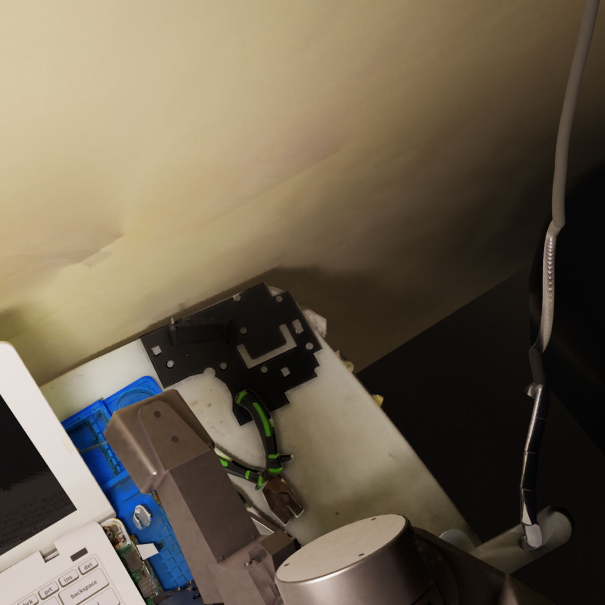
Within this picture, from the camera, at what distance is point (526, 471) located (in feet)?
1.90

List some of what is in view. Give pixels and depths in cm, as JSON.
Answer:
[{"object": "flat black sheet", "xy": [253, 310], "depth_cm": 69.3}]

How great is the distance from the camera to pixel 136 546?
1.907 ft

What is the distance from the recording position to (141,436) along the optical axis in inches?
16.17

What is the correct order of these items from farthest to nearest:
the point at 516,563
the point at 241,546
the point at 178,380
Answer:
the point at 178,380
the point at 516,563
the point at 241,546

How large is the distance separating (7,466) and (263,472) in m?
0.20

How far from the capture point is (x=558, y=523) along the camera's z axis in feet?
2.01

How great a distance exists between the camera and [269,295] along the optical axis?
2.299ft

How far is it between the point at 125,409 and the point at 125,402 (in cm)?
23.4

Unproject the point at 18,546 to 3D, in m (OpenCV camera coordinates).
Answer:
(-0.211, 0.182, 0.554)

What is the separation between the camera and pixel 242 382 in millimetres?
661

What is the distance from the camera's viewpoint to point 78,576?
1.827 feet

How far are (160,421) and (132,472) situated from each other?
0.103 feet

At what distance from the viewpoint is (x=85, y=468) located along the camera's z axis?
1.814ft

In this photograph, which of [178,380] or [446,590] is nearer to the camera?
[446,590]

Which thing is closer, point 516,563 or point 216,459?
point 216,459

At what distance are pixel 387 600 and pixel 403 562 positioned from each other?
0.057ft

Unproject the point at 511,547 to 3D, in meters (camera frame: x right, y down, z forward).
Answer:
(0.169, 0.198, 0.602)
